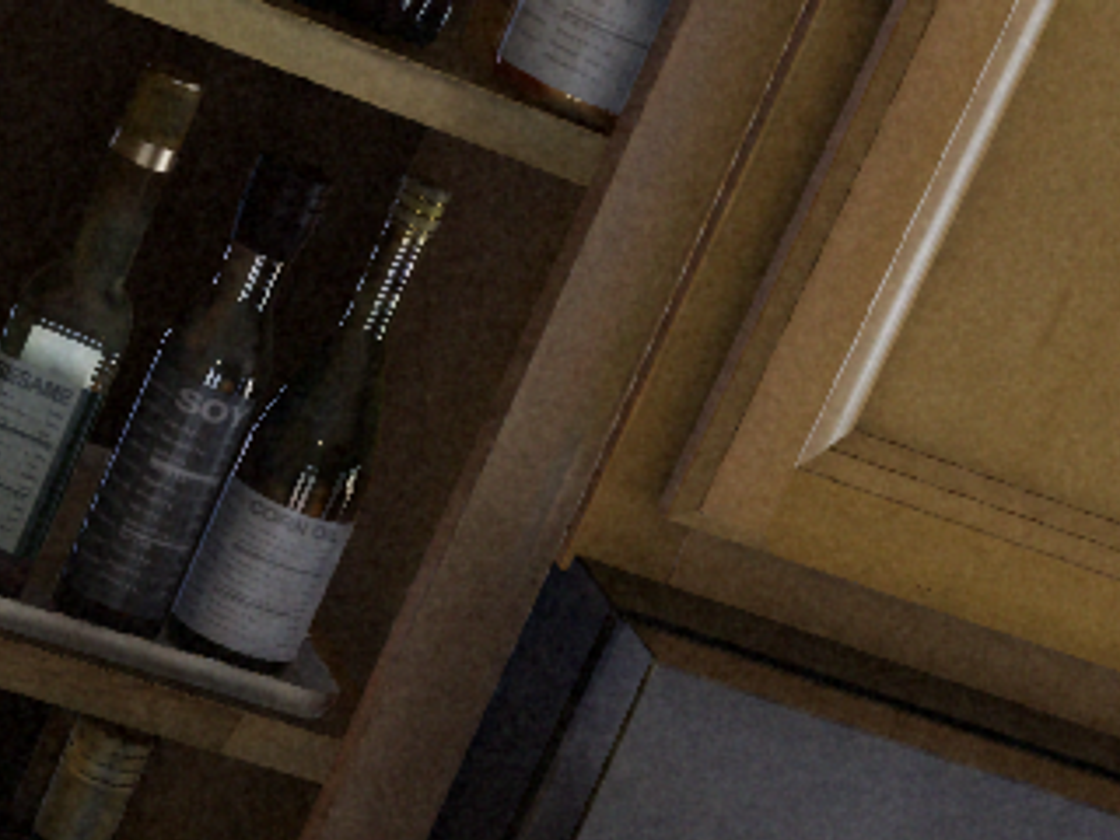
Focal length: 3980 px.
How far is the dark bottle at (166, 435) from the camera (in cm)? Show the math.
Real size ≈ 4.3 cm
Edges: (126, 418), (233, 463)
Apparent size = √((233 - 126)² + (463 - 418)²) = 116 px
Depth = focal length · real size / apparent size = 3980 · 4.3 / 116 = 147.5 cm
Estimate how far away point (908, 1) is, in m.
1.445
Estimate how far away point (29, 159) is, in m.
1.685
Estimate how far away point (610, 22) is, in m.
1.468
